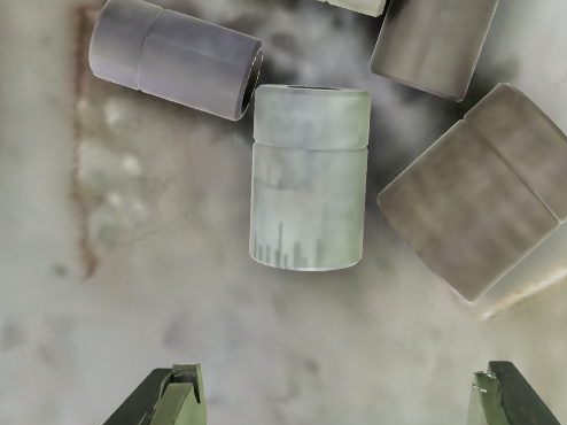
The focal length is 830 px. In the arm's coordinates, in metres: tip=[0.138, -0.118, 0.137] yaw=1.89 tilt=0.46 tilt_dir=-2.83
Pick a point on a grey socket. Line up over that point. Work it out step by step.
Grey socket: at (301, 230)
Where the gripper would land: (349, 244)
Gap right in the picture ≈ -0.010 m
Gap up in the picture ≈ 0.004 m
Picture right, in the arm's axes = (cos(yaw), sin(yaw)) = (cos(1.89), sin(1.89)) = (-0.314, 0.949)
Picture up, in the arm's axes = (-sin(yaw), cos(yaw)) = (-0.949, -0.314)
Move = gap right × picture right + gap up × picture up = -0.010 × (-0.314, 0.949) + 0.004 × (-0.949, -0.314) = (-0.001, -0.011) m
New position = tip + move = (0.138, -0.118) + (-0.001, -0.011) = (0.137, -0.129) m
Length of the move = √((-0.001)² + (-0.011)²) = 0.011 m
Lined up before moving (within 0.02 m)? 0.011 < 0.02, so yes
